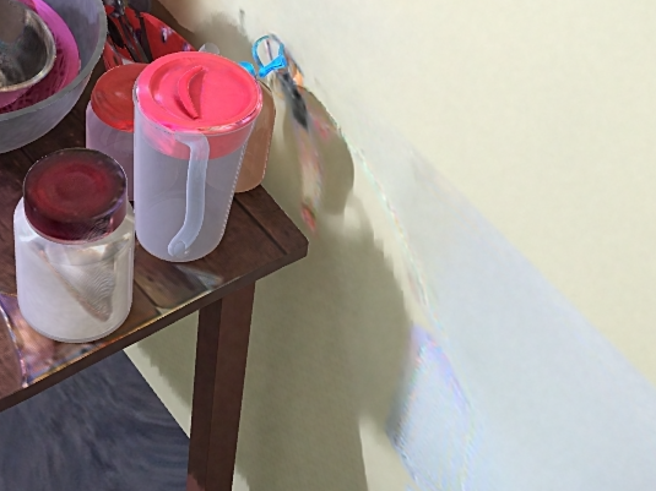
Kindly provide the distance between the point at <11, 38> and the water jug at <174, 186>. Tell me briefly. Around 0.4 metres, point to point.
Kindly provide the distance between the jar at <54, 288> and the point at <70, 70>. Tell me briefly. Around 0.4 metres, point to point.
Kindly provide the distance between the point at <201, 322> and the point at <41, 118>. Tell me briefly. Around 0.4 metres, point to point.
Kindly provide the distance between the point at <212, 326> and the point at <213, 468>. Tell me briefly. Around 0.3 metres, point to point.
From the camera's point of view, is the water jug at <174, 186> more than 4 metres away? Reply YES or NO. NO
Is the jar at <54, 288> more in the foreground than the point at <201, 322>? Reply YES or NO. YES
